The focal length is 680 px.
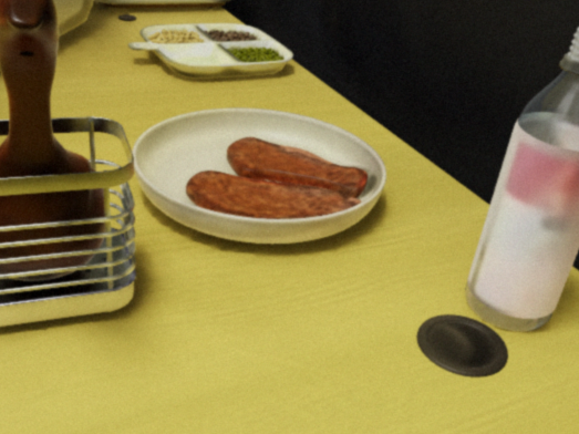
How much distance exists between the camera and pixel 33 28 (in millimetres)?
264

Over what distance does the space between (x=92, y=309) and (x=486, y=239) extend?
249mm

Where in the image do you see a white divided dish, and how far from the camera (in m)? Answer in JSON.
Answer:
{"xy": [210, 62], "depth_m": 0.846}

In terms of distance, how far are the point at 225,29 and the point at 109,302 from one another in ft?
1.975

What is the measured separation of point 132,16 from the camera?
983 mm

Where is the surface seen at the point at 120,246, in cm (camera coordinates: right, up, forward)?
(-9.7, -1.7, 39.6)

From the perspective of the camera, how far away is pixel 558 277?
1.390 feet

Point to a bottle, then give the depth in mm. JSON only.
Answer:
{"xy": [555, 208], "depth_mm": 396}

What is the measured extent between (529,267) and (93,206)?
0.264 m

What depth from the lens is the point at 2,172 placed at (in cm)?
36.0

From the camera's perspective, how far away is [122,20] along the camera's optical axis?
96.7 cm

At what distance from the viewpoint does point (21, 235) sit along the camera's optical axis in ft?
1.225

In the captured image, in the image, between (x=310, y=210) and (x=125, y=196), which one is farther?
(x=310, y=210)

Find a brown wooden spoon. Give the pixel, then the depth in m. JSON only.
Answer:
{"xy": [27, 22], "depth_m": 0.262}

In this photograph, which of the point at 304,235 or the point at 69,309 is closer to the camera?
the point at 69,309

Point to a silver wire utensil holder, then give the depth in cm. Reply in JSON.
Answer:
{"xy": [3, 302], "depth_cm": 38.9}

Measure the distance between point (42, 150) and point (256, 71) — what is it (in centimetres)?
49.3

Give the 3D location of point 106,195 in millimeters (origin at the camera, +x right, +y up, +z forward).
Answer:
(-99, 12, 377)

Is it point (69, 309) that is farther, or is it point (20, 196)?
point (69, 309)

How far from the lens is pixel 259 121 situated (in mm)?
650

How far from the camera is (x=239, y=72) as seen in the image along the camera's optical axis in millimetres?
809
